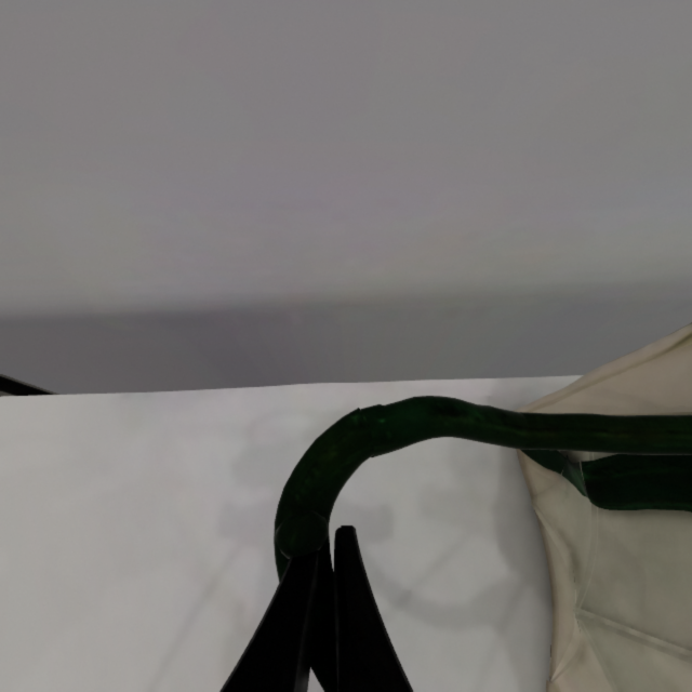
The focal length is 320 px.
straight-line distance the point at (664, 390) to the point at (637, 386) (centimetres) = 2
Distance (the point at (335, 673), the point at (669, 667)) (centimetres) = 17
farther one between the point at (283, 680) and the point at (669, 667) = point at (669, 667)
